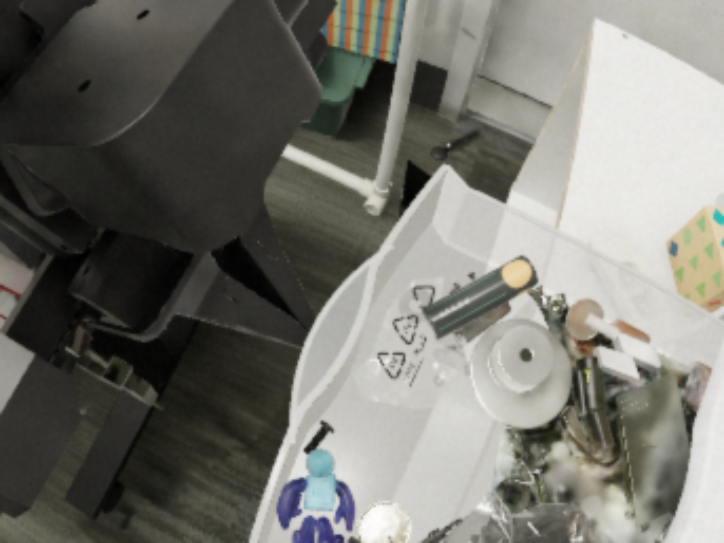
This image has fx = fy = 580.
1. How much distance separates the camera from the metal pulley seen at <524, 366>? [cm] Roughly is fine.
Measured from the camera, the metal pulley seen at <524, 366> is 22 cm away.
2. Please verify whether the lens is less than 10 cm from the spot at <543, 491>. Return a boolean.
False
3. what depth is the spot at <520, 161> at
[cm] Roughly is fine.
Seen from the camera, the spot at <520, 161> lies at a depth of 146 cm.
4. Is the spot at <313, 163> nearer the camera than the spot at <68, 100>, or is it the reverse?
Of the spot at <68, 100> and the spot at <313, 163>, the one nearer the lens is the spot at <68, 100>.
